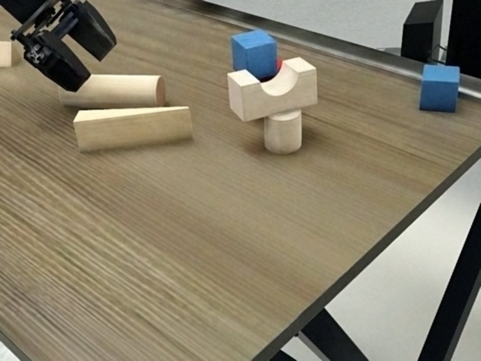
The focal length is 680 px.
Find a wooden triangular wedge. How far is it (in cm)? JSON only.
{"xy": [159, 127], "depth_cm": 53.8}
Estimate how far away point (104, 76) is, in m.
0.588
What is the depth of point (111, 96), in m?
0.582
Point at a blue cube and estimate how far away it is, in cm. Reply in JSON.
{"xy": [441, 90], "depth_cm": 55.2}
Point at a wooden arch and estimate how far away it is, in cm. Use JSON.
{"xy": [246, 103], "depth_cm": 49.7}
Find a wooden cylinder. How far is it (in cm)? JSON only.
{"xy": [286, 138], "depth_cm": 51.4}
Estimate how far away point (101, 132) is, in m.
0.533
